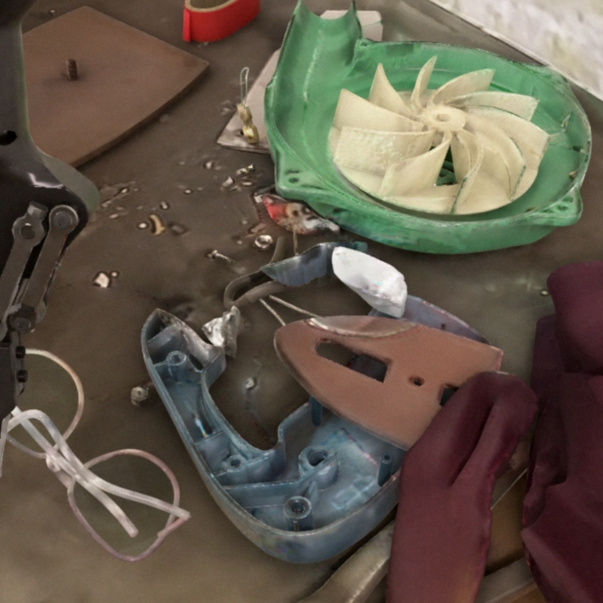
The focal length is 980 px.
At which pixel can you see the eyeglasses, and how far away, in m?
[145, 501], 0.418 m

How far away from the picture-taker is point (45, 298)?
374 mm

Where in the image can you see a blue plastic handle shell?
(287, 486)

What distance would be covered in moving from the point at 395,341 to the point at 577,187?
14.9 cm

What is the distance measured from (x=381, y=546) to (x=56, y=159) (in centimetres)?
21.6

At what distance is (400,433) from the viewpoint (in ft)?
1.477

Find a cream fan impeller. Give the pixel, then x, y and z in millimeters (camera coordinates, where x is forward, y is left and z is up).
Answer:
[401, 163], at (535, -55, 75)

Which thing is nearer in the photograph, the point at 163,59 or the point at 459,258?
the point at 459,258

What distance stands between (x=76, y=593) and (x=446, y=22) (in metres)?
0.463

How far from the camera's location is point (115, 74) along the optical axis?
2.237ft

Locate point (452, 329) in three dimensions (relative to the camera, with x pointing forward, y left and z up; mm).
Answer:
(516, -80, -15)

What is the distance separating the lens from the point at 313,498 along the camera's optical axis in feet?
1.470

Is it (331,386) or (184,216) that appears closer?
(331,386)

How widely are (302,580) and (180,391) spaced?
120 millimetres

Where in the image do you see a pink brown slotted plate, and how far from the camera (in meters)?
[414, 351], 0.482 meters

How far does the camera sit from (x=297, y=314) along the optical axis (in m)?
0.540

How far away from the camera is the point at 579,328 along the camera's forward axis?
38.5cm

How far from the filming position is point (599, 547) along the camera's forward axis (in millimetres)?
373

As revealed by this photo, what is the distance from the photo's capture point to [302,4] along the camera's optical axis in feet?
2.281

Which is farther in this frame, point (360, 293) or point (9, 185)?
point (360, 293)

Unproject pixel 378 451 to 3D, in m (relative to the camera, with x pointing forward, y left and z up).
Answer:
(0.476, -0.037, -0.073)
